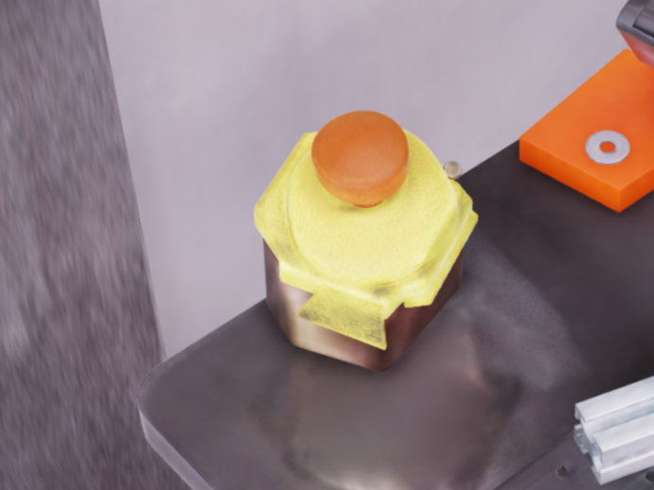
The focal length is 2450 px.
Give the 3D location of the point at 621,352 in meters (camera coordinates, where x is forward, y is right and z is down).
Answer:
(1.045, 0.126, 0.046)

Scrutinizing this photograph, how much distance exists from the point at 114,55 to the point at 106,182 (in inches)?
10.94

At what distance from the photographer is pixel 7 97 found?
1.189 m

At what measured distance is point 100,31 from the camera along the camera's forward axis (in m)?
1.209

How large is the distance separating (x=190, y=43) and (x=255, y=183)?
188 mm

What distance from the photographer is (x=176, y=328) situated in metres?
1.797

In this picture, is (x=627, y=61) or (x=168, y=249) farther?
(x=168, y=249)

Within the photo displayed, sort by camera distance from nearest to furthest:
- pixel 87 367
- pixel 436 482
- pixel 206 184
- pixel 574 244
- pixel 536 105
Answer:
1. pixel 436 482
2. pixel 574 244
3. pixel 87 367
4. pixel 206 184
5. pixel 536 105

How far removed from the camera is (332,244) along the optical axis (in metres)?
1.003

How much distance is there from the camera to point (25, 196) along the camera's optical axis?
1245 mm

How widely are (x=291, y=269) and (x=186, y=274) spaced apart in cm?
76.2

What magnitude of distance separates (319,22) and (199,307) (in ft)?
0.784

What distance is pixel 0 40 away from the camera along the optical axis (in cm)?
116.2

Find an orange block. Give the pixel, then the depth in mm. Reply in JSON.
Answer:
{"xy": [626, 86], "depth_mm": 1117}

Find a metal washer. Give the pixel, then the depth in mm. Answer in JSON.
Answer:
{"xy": [608, 136], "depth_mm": 1096}

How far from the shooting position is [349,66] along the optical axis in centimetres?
177.9

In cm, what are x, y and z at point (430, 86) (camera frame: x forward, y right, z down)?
(188.9, 8.0, -12.3)

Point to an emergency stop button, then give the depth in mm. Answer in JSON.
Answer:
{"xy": [344, 205], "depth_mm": 1009}

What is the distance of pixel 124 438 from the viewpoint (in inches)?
57.01

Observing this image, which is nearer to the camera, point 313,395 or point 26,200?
point 313,395
